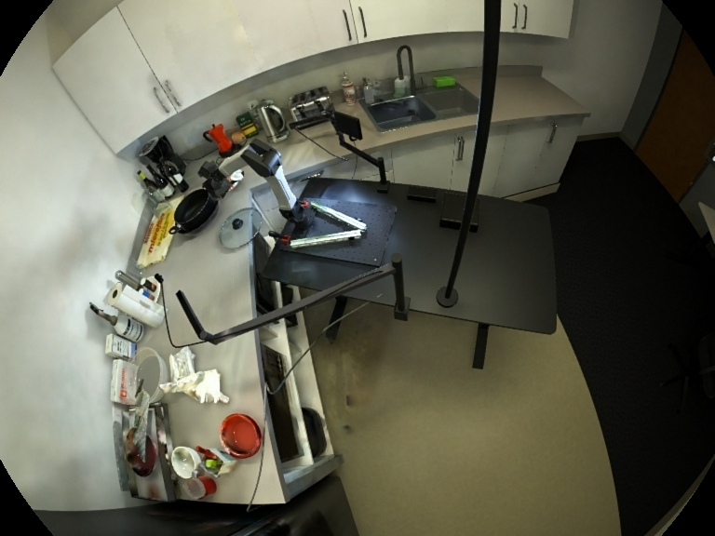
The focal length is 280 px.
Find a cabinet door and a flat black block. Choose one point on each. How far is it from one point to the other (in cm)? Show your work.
Cabinet door: at (174, 43), depth ≈ 85.0 cm
Flat black block: at (424, 194), depth ≈ 117.5 cm
Gap in the image plane ≈ 143.9 cm
Depth gap = 117.5 − 85.0 = 32.5 cm
Distance = √(gap in the image plane² + depth gap²) = √(143.9² + 32.5²) = 147.5 cm
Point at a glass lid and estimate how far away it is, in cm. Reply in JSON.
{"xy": [242, 224], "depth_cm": 124.9}
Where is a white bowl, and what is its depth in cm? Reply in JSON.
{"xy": [185, 460], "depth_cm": 75.5}
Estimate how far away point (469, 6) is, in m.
1.001
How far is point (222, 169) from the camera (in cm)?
94.4
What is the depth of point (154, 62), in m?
0.884
